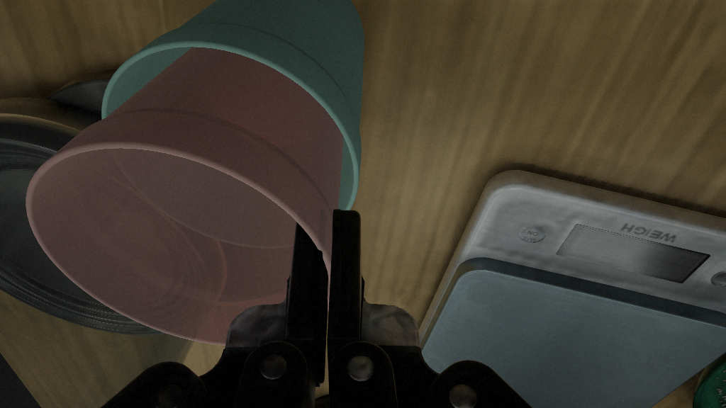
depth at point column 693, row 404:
12.7 inches
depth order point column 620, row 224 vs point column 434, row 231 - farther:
point column 434, row 231
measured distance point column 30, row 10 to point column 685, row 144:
11.3 inches
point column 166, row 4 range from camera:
8.4 inches
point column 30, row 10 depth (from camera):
8.9 inches
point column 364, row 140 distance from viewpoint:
9.7 inches
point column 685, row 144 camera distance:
8.7 inches
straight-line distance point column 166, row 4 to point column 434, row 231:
6.6 inches
